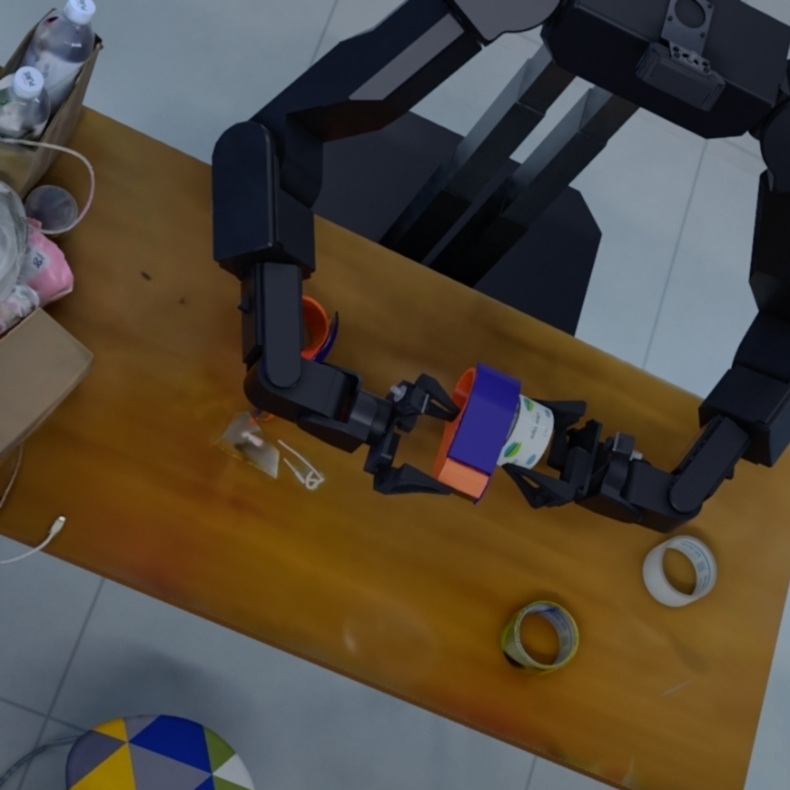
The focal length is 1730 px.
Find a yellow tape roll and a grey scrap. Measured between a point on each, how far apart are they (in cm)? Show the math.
Yellow tape roll: at (520, 662), depth: about 214.1 cm
Grey scrap: at (254, 449), depth: about 212.1 cm
Difference across the image: about 42.0 cm
Depth difference = 214.1 - 212.1 = 2.0 cm
Total distance = sqrt(difference across the image^2 + depth difference^2) = sqrt(42.0^2 + 2.0^2) = 42.0 cm
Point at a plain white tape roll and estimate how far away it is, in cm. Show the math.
Pixel: (652, 574)
Edges: (647, 587), (712, 554)
Size in the image = sqrt((712 - 647)^2 + (587 - 554)^2) = 73 px
True size: about 9.6 cm
Distance = focal length * true size / size in the image = 1730 * 9.6 / 73 = 227.5 cm
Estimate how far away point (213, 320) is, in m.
2.154
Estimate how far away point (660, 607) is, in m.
2.270
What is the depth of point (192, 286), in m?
2.157
